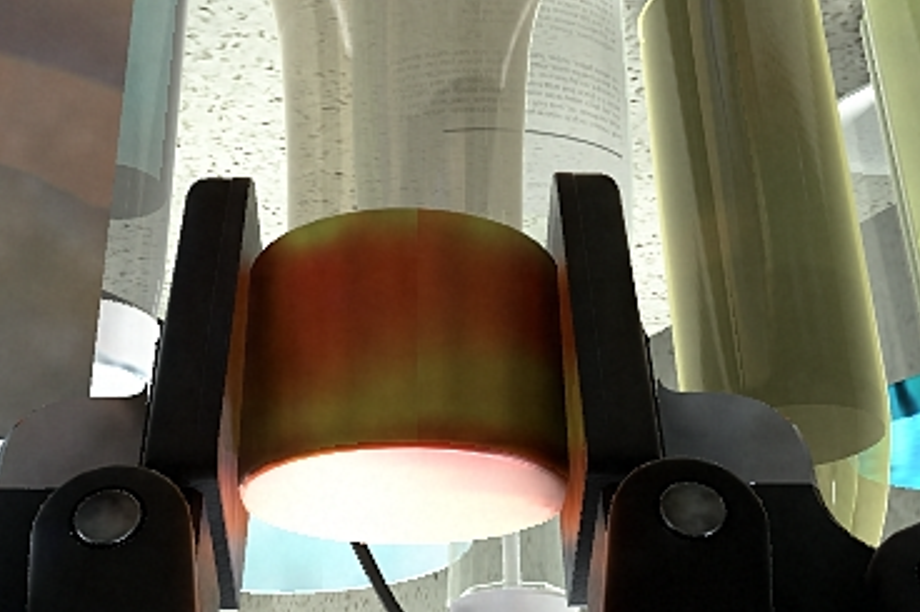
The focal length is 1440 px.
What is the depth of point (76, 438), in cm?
12.0
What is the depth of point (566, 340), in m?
0.130
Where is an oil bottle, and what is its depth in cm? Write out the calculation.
Position in the image: (798, 283)
Opposite edges: (665, 277), (862, 244)
Span in pixels = sqrt((862 - 665)^2 + (277 - 244)^2) = 200 px
Actual span ≈ 6.2 cm
Distance = focal length * actual span / span in pixels = 1440 * 6.2 / 200 = 44.6 cm
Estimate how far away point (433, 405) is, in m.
0.119
